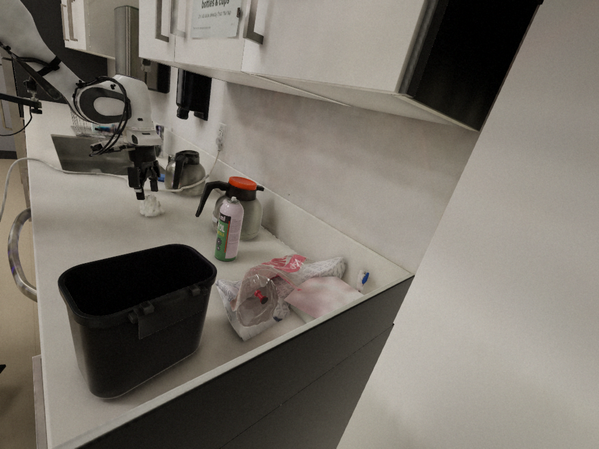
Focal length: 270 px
Query: Which one's nearer, pixel column 212, row 163 or the curved metal bar near column 14, row 259? Answer in JSON.
Result: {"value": "curved metal bar near column 14, row 259"}
Query: Need depth of the plastic bag near column 252, row 311 from the camera. In centimetres, please. Answer in JSON.
Result: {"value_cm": 48.9}
Query: Using depth, how far is the curved metal bar near column 14, row 259 from the black landfill bin near column 144, row 334? In centimetres, please. Answer in JSON.
Result: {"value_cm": 65.6}
Query: Check: the steel coffee pot near column 181, row 165 nearer than 70 centimeters to camera? Answer in JSON.
Result: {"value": false}
Query: Distance of the spray can near column 232, row 218 from the lens? In centimetres, please. Answer in JSON.
Result: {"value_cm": 71.6}
Query: From the viewpoint of this shot, is the crumpled white paper near column 147, row 204 under 60 centimeters away? Answer in JSON.
Result: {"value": false}
Query: how far is the plastic bag near column 252, row 311 from the steel coffee pot near column 181, row 165 in real life
In centimetres, please. Answer in JSON.
Result: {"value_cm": 77.9}
Query: Any idea how far the spray can near column 232, row 218 is from the crumpled white paper near column 147, row 204? In centimetres, please. Answer in JSON.
Result: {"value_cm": 37.3}
